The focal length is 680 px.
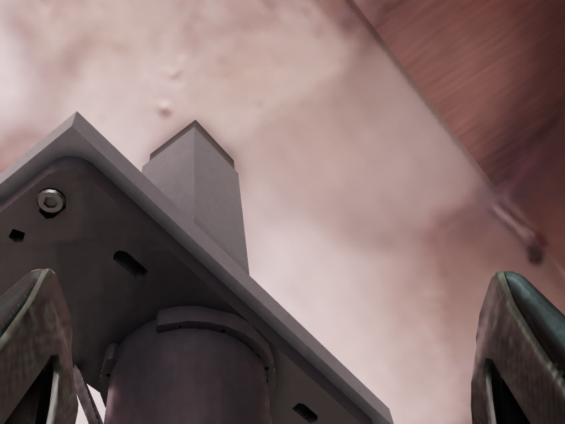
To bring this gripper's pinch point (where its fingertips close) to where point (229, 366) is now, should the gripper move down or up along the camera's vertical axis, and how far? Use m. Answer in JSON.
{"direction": "down", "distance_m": 0.042}

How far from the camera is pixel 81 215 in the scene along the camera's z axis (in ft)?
0.764

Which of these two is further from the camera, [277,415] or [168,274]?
[277,415]

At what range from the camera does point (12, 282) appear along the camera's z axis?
0.245 meters

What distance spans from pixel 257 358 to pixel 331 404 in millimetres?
53

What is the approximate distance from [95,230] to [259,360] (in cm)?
8.2

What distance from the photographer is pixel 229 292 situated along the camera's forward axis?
269mm

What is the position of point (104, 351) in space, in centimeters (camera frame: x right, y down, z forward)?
(-7.1, 5.5, 26.8)

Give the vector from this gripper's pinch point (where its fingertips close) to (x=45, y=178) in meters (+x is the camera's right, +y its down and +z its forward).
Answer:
(-0.077, -0.025, 0.124)

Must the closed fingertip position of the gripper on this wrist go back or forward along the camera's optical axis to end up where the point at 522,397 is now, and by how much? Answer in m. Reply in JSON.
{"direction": "back", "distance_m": 0.019}

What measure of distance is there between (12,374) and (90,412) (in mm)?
178

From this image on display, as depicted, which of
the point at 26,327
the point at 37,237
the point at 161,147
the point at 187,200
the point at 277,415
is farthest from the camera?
the point at 161,147

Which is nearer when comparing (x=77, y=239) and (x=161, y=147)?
(x=77, y=239)

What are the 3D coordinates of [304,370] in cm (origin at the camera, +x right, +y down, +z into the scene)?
(0.9, 6.7, 28.7)

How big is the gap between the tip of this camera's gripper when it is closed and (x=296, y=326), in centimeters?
19.8

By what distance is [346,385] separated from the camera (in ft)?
1.011

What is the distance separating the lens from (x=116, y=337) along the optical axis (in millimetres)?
264

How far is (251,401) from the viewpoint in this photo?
23.9 cm

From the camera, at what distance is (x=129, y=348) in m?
0.257

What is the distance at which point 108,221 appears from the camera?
0.235 metres

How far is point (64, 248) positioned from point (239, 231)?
0.136 m

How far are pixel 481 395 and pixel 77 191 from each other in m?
0.168

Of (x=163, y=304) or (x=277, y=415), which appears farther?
(x=277, y=415)

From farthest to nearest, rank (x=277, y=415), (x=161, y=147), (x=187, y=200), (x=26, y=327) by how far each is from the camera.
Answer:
(x=161, y=147), (x=187, y=200), (x=277, y=415), (x=26, y=327)

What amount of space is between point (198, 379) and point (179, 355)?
0.014m

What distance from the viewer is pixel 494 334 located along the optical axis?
0.092 m

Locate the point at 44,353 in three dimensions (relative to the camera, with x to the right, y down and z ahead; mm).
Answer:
(-32, 19, 90)
